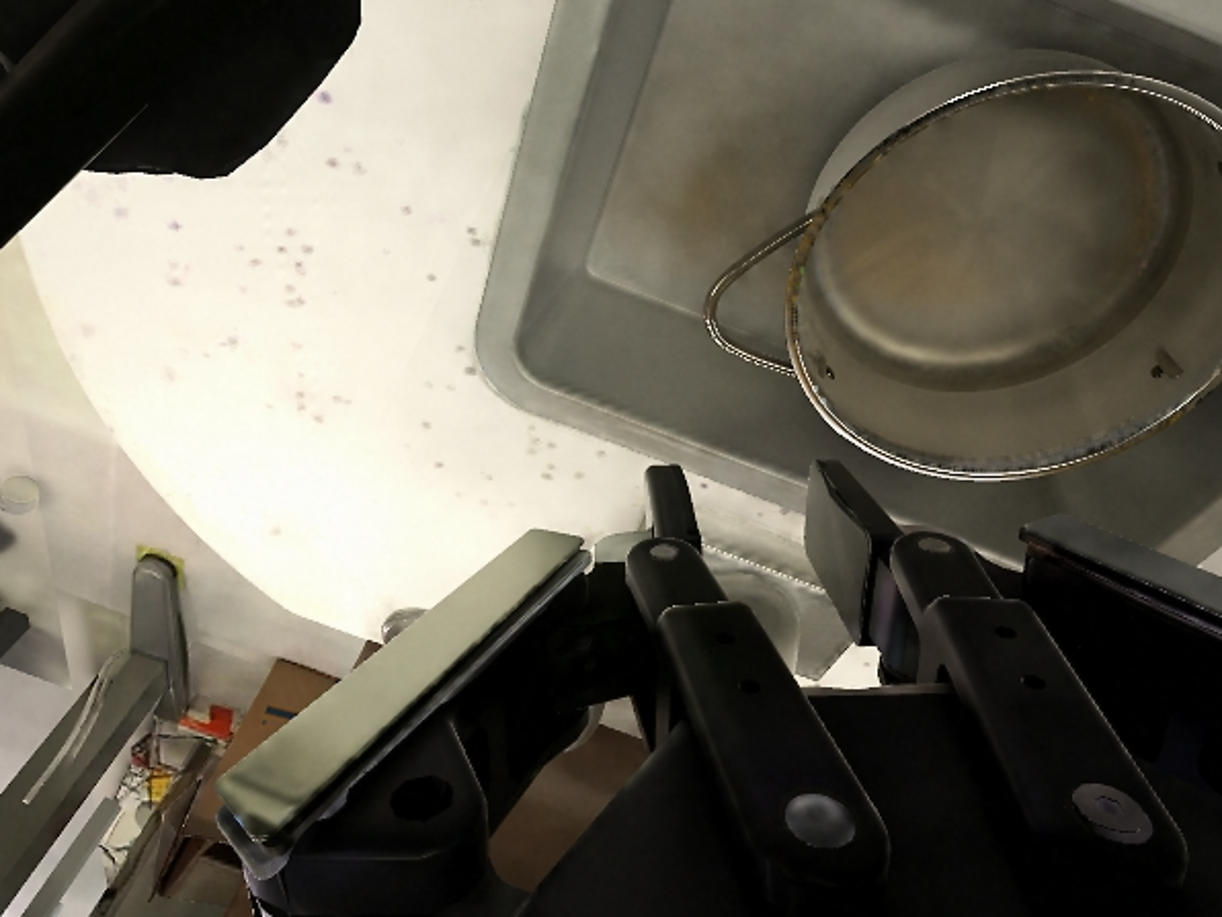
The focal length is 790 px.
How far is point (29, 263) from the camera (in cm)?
28.7
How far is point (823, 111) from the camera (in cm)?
26.5
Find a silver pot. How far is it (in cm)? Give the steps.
Pixel: (1079, 187)
Opposite edges: (862, 119), (1168, 425)
Apparent size = √((1168 - 862)² + (425 - 119)²) = 433 px
True size ≈ 13.2 cm
Distance from the camera = focal length · true size / apparent size = 790 · 13.2 / 433 = 24.1 cm
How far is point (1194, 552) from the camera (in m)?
0.260
